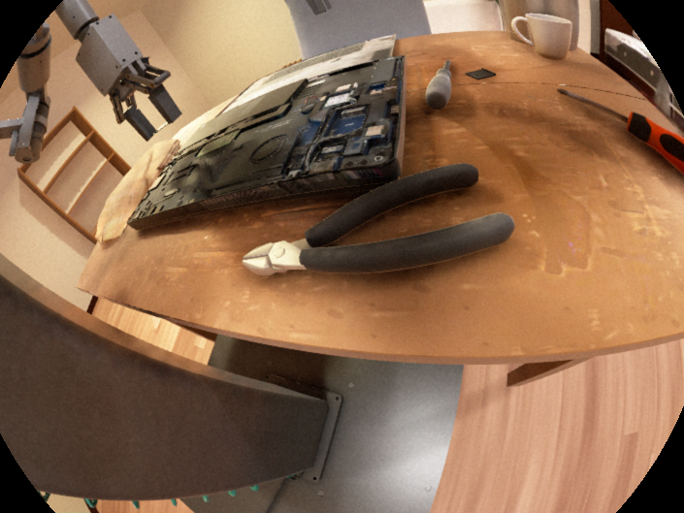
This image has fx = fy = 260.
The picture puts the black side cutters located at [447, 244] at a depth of 104 mm.
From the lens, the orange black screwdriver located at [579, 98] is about 131 mm away.
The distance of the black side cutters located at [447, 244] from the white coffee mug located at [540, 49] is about 354 mm.
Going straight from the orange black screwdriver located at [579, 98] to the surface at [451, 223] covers 200 mm.
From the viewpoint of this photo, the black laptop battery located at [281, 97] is 279 mm away.
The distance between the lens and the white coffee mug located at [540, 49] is 190 mm.
